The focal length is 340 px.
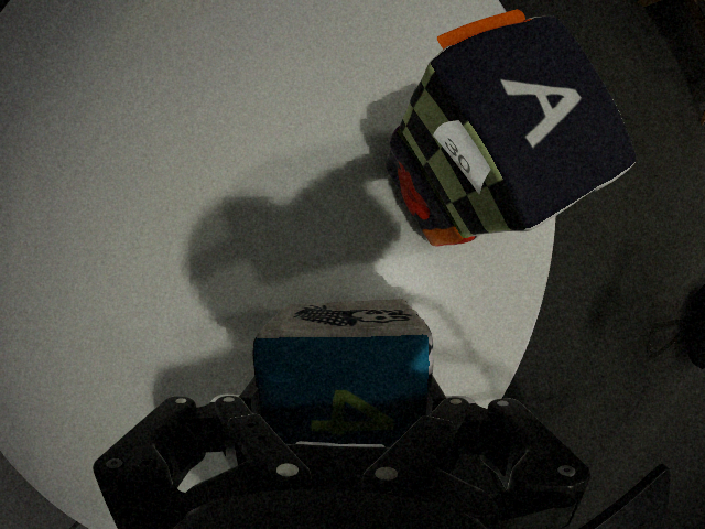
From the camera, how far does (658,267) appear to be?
100.3 cm

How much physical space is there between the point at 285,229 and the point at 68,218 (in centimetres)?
24.2

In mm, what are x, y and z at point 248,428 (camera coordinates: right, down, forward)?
(-32, 51, 94)

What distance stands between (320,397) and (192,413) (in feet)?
0.18

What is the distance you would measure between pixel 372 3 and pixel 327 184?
0.605 ft

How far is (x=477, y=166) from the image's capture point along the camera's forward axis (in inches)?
3.78

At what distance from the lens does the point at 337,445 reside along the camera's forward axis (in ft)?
0.33

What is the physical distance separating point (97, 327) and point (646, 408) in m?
1.88

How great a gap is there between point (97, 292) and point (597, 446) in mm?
1714

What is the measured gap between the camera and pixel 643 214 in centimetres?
98.9

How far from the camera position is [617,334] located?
1.02m

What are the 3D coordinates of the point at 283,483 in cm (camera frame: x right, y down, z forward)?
(-1.7, 5.3, 6.9)

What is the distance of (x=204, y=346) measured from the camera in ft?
0.88

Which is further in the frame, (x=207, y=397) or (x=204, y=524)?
(x=207, y=397)

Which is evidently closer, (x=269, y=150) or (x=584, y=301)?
(x=269, y=150)

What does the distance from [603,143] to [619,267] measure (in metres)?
1.28

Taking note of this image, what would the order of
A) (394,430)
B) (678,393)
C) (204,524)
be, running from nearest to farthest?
1. (204,524)
2. (394,430)
3. (678,393)

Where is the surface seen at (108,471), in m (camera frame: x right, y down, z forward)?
(-0.066, 0.056, 0.063)

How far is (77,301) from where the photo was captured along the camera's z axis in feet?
0.88

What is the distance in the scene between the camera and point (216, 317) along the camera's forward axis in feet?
0.88

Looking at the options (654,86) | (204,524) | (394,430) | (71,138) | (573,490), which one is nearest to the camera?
(204,524)

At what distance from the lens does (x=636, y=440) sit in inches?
41.55

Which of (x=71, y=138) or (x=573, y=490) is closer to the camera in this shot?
(x=573, y=490)
